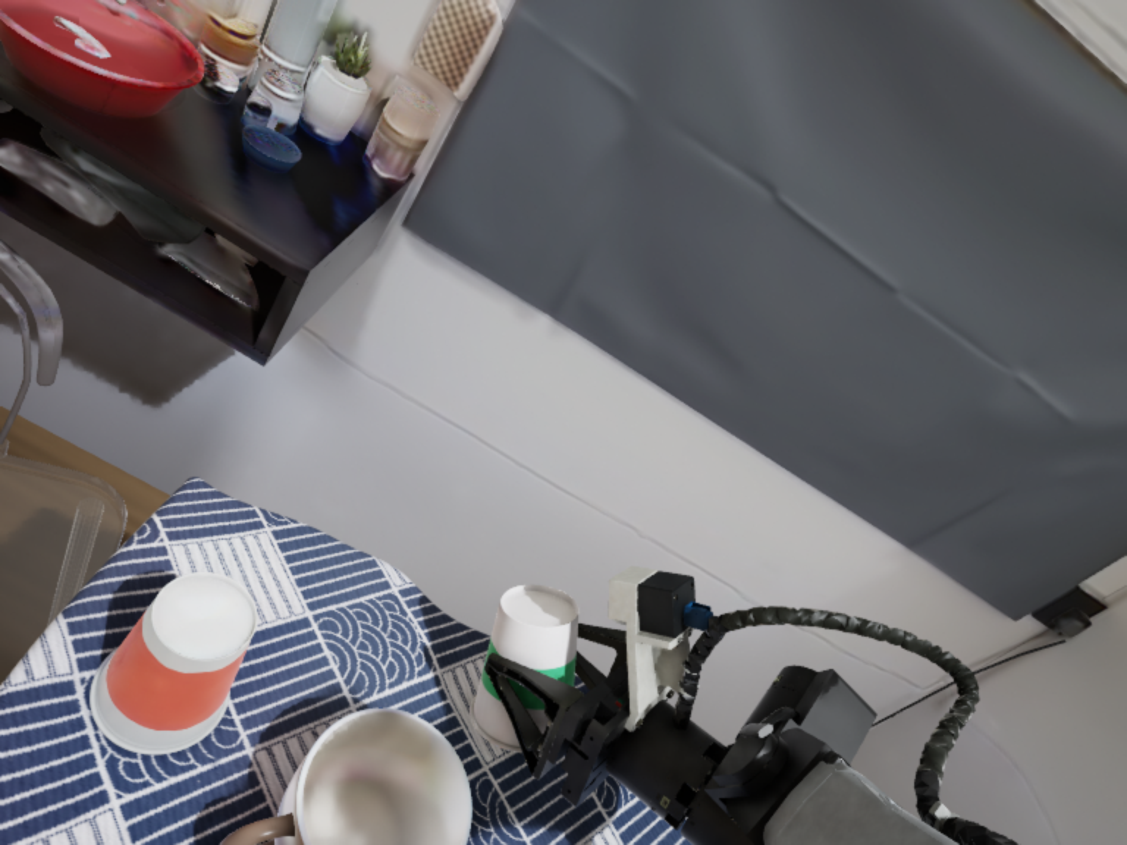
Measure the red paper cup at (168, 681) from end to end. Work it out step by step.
True span ≈ 11.1 cm
Endpoints: (118, 744), (244, 589)
Span in the image = √((244 − 118)² + (744 − 589)²) = 200 px
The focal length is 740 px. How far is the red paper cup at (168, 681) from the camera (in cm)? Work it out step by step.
Distance = focal length × true span ÷ span in the image = 740 × 11.1 ÷ 200 = 41.1 cm
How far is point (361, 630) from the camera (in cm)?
55.3
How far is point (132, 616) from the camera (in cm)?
46.9
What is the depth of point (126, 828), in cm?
39.7
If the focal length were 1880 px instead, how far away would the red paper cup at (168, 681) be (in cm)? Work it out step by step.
Distance = focal length × true span ÷ span in the image = 1880 × 11.1 ÷ 200 = 104.3 cm
